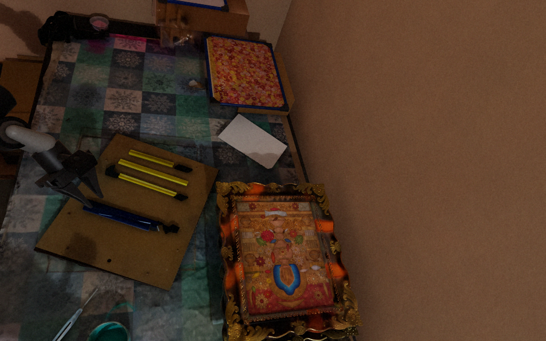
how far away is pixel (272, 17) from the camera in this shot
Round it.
~1.35 meters.
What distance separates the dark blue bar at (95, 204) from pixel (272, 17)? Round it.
~1.00 meters.
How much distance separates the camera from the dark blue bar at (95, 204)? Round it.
~0.76 meters.
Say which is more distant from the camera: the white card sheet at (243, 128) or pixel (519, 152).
The white card sheet at (243, 128).
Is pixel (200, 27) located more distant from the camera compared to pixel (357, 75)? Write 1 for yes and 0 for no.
1
